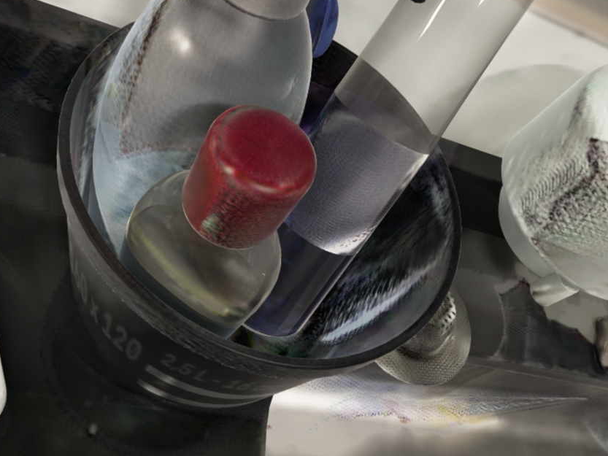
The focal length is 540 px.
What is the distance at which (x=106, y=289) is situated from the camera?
18.5cm

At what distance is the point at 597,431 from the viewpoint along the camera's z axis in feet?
1.708

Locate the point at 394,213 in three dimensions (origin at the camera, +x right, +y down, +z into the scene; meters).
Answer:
(0.047, -0.008, 0.279)

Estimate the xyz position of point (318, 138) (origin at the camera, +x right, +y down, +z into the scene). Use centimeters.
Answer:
(0.6, -3.9, 23.3)

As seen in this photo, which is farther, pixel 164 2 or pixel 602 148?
pixel 602 148

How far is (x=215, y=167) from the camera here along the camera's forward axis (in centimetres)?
12.2

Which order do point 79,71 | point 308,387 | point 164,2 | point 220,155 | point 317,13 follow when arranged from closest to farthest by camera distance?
point 220,155
point 164,2
point 79,71
point 317,13
point 308,387

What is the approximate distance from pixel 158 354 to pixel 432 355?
19.8 centimetres

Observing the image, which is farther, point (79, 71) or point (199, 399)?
point (199, 399)

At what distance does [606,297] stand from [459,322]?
4.53 inches

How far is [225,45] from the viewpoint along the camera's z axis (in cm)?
15.0

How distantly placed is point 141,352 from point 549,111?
219 mm

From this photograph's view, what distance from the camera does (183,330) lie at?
0.165 metres

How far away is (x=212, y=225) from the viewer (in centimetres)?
13.6

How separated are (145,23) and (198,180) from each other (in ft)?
0.204

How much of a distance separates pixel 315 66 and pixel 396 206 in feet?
0.271

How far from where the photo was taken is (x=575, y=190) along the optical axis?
237 mm

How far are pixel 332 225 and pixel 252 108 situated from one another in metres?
0.113

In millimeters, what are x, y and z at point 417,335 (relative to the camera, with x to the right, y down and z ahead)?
(68, 65, 327)

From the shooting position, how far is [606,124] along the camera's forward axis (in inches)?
8.96

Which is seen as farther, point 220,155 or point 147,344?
point 147,344

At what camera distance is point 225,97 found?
157 millimetres

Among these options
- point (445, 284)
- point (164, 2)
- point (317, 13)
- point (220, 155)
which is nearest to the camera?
point (220, 155)
